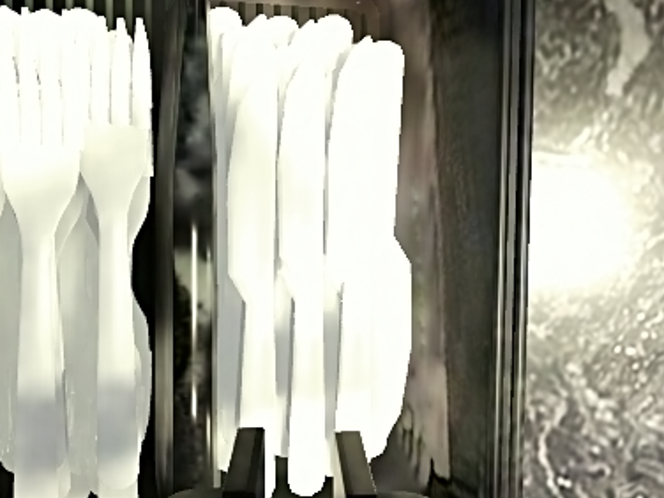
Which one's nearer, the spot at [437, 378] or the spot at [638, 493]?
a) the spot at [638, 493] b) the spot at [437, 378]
b)
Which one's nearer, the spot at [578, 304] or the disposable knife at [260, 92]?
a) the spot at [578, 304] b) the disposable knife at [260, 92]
b)
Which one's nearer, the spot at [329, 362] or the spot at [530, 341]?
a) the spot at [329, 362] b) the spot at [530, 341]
a)
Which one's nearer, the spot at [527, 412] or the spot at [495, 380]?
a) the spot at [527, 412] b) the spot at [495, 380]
b)
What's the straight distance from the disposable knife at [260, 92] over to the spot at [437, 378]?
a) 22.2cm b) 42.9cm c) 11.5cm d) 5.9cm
c)
